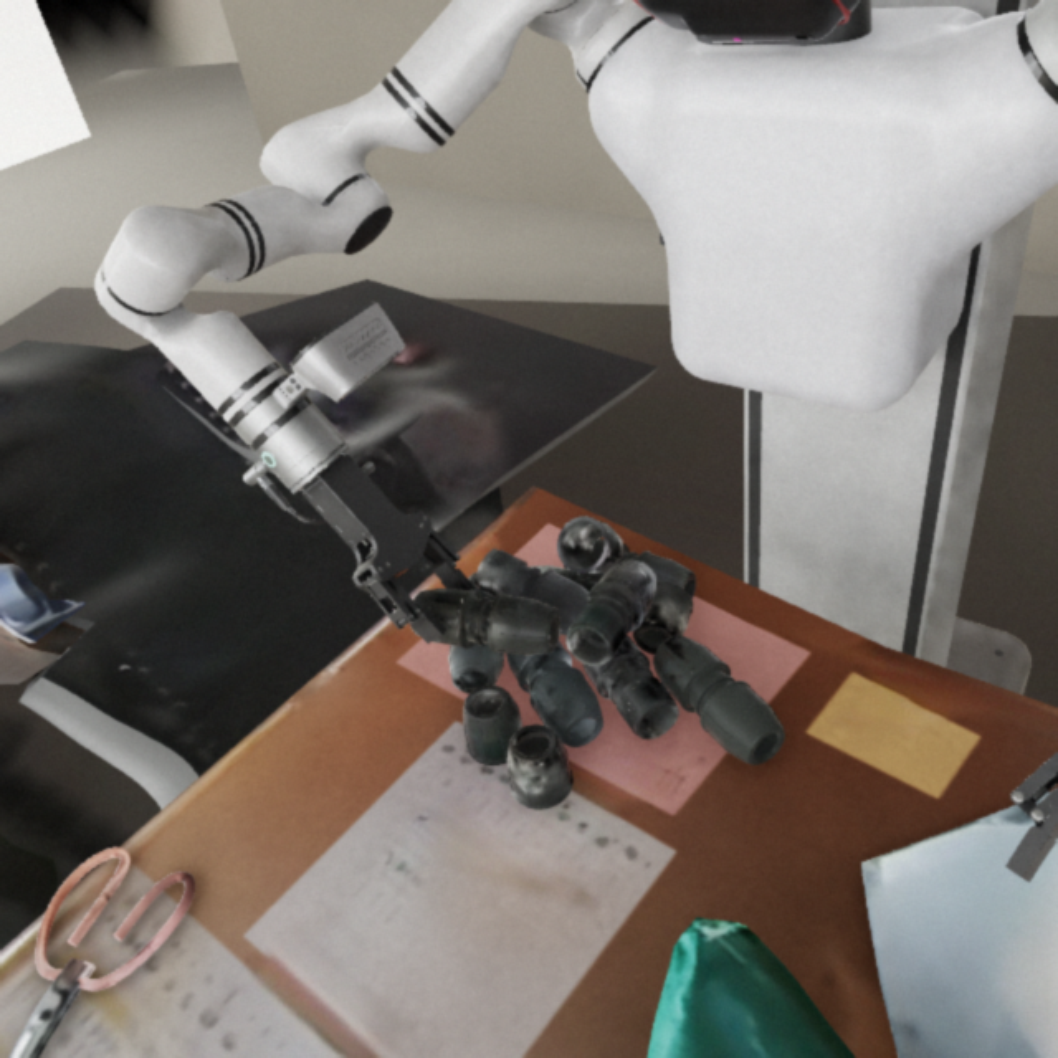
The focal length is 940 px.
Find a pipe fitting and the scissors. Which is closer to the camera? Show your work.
Pipe fitting: pixel (625, 605), depth ≈ 70.5 cm
Scissors: pixel (48, 1020), depth ≈ 59.2 cm
Depths: 59.2 < 70.5
Closer to the camera: scissors
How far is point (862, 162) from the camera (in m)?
0.625
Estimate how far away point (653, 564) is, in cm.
79.3
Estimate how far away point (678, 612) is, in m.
0.752
